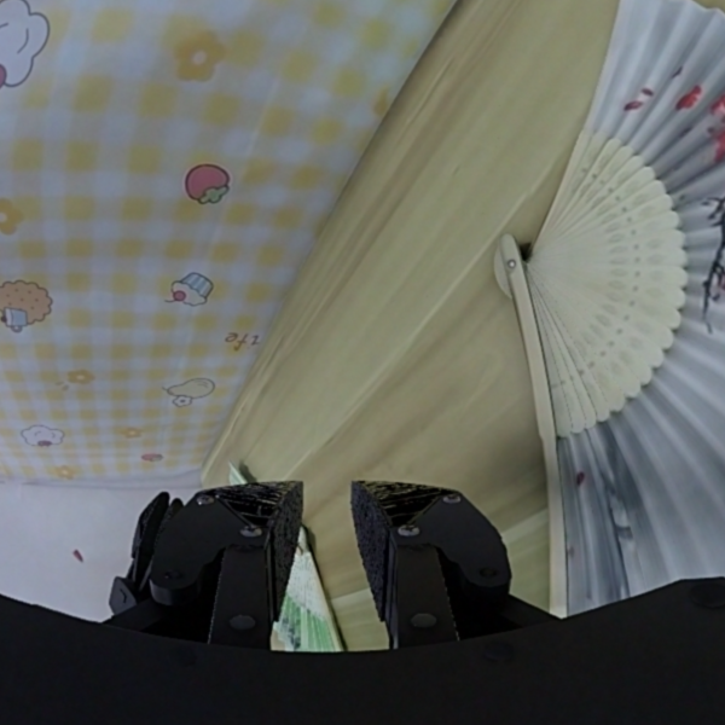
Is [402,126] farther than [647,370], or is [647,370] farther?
[402,126]

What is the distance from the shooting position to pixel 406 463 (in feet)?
0.870

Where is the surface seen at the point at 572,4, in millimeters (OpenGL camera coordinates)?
(138, 211, -141)

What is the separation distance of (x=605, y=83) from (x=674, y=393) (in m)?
0.155

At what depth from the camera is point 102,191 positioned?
21.7 cm

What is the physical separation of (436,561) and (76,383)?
18.35 inches

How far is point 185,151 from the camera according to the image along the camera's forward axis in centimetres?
22.6

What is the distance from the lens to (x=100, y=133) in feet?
0.591

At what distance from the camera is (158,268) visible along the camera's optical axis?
0.318 m

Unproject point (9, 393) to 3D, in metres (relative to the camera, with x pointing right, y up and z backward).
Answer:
(-0.423, -0.049, -0.332)

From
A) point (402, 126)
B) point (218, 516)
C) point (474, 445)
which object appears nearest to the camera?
point (218, 516)

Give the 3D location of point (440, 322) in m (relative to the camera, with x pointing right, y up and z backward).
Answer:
(0.050, 0.025, -0.245)

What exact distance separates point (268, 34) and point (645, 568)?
35.9cm

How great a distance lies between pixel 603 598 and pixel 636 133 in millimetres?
221

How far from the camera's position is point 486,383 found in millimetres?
217

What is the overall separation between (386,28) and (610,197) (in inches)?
7.89

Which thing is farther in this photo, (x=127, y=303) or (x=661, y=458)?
(x=127, y=303)

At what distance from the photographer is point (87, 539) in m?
0.489

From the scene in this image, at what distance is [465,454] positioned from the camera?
0.226 m

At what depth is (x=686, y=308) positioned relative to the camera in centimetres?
12.3

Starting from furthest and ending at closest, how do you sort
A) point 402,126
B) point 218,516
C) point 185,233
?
point 185,233, point 402,126, point 218,516

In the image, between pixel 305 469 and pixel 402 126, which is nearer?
pixel 402 126

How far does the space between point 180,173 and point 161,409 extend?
0.350 metres
